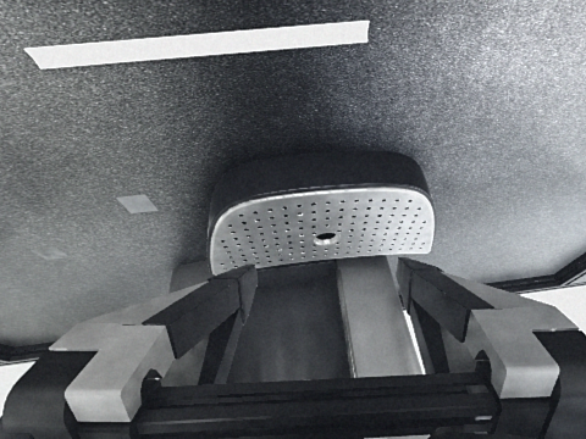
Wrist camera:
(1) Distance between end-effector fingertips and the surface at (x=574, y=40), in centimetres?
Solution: 17.5 cm
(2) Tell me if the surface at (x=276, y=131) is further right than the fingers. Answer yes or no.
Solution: no
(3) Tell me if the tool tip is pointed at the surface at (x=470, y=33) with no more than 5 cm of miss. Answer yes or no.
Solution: no
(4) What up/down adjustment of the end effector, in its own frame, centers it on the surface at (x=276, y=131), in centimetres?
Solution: up: 5.7 cm
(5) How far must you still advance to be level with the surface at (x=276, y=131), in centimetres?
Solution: 6.0 cm
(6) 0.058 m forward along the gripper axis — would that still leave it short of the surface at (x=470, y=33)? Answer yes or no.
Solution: no
